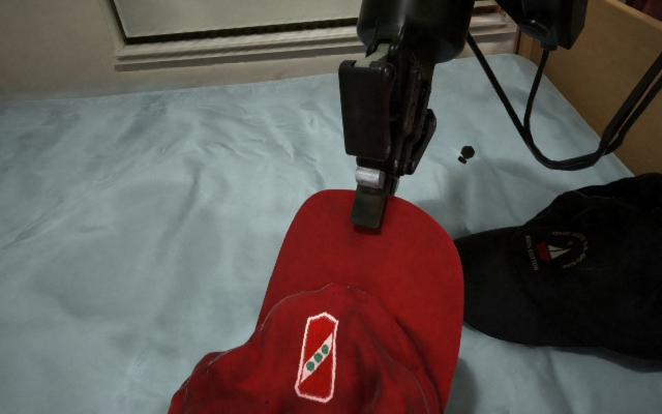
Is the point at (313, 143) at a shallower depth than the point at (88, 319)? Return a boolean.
False

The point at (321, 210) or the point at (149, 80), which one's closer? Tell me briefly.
The point at (321, 210) sits closer.

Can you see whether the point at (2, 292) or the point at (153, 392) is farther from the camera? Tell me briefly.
The point at (2, 292) sits farther back.

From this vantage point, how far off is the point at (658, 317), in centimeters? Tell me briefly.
Its depth is about 37.3 centimeters.

